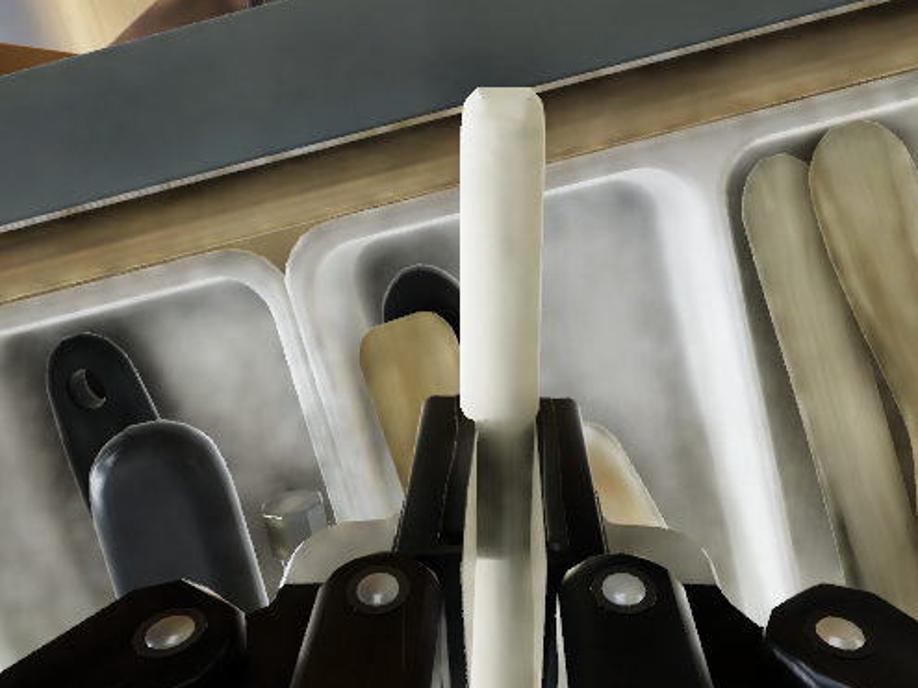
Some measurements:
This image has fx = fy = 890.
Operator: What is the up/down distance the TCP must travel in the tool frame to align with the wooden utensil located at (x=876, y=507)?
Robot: Move 6.7 centimeters down.
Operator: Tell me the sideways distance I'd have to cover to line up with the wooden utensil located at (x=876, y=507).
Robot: My estimate is 9.8 centimeters right.
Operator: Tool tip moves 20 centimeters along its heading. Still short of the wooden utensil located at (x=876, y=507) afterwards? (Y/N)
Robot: N
